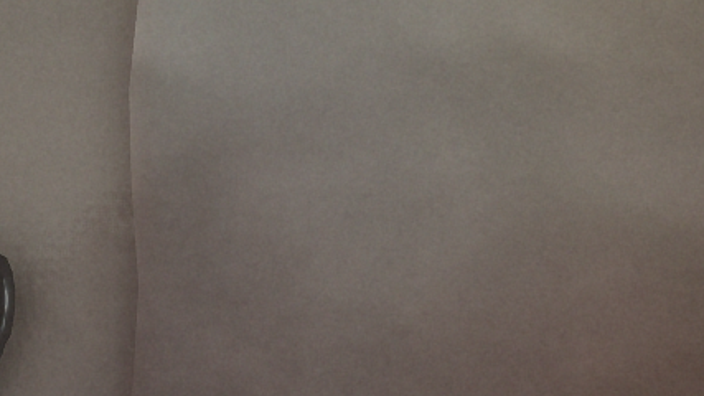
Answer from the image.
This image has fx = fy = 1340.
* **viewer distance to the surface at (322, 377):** 138 millimeters
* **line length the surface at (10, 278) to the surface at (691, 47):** 70 millimeters
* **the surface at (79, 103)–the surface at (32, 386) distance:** 30 millimeters
